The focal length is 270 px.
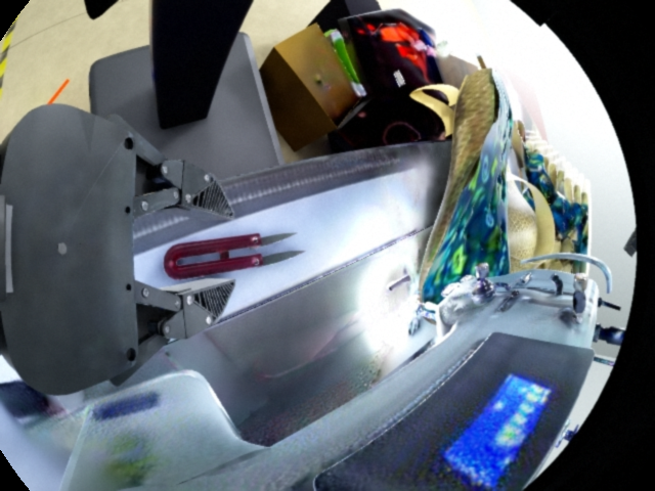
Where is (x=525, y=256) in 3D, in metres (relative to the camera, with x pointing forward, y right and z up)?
(0.389, 0.359, -0.019)

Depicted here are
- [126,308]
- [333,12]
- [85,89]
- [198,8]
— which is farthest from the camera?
[333,12]

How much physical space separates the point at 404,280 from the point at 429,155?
0.19 meters

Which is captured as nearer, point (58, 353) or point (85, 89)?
point (58, 353)

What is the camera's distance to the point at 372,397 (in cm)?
13.5

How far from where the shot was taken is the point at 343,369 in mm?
296

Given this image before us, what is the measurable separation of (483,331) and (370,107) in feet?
2.71

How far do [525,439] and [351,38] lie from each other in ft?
3.42

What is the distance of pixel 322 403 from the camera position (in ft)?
0.93

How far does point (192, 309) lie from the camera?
127 millimetres

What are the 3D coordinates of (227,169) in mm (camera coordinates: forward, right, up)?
(718, -292, 223)

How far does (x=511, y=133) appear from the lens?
30.5 cm

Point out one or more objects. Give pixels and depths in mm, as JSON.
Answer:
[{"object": "carton", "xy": [314, 109], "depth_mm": 800}, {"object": "red thread snips", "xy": [252, 241], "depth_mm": 223}]

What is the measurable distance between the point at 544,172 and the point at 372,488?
760mm

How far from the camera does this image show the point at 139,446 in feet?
0.34

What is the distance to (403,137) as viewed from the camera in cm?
82.9

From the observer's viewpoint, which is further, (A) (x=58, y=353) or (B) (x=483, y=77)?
(B) (x=483, y=77)

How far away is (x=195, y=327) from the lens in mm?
128
